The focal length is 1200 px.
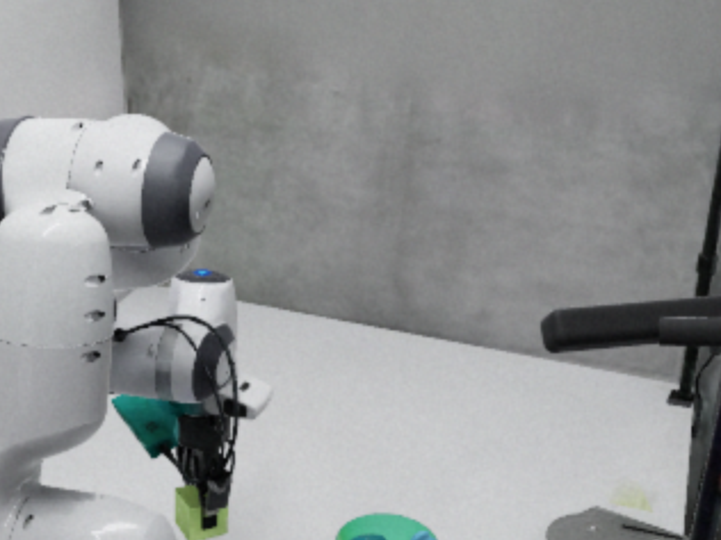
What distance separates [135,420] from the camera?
1.492 m

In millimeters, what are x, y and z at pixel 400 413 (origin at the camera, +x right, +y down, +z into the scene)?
(74, 266, 2221)

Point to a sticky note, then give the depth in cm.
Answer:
(630, 495), 201.6 cm

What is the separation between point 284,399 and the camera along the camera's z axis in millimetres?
2244

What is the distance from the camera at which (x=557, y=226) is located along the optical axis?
2337mm

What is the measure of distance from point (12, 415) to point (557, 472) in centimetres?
128.0

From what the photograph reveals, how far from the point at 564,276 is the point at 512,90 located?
0.390 metres

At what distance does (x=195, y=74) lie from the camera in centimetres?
244.7

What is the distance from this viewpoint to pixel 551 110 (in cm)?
225.4

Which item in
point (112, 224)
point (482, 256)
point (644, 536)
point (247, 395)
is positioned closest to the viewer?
point (112, 224)

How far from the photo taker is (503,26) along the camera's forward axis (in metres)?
2.221

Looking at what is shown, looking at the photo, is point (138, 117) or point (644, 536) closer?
point (138, 117)

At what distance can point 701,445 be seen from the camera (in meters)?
2.421

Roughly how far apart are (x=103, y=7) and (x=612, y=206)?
104.4 cm

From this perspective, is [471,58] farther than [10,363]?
Yes

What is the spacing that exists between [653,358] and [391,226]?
1.930ft

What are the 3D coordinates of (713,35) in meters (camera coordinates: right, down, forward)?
(0.626, -0.417, 2.115)

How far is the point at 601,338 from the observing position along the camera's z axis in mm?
897

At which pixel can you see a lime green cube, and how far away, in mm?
(192,527), 1576 mm
